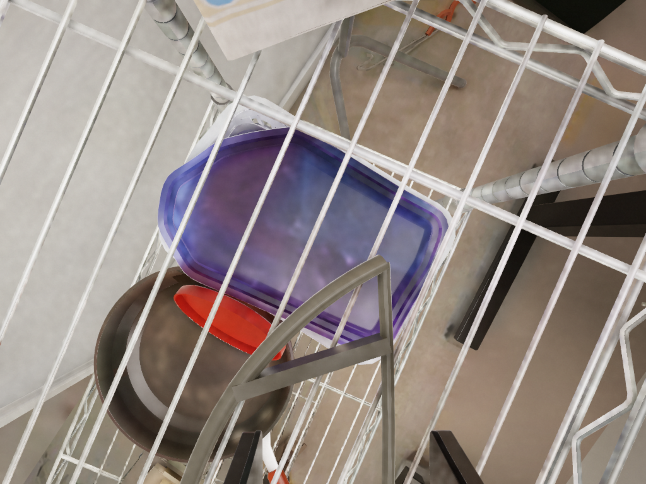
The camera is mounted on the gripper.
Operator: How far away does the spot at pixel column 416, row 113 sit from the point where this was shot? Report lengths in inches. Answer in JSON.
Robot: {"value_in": 44.7}
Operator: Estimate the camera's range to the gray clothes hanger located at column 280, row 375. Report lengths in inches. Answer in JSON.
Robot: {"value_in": 5.6}
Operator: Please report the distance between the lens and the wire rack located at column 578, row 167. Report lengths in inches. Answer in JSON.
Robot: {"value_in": 9.5}
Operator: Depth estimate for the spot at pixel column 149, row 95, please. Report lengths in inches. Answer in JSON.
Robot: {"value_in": 20.8}
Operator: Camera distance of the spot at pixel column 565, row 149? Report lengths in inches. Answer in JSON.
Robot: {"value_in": 44.7}
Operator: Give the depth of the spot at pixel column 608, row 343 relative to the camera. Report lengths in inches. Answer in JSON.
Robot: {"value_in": 7.3}
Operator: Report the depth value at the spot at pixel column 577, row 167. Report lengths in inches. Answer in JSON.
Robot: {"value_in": 9.6}
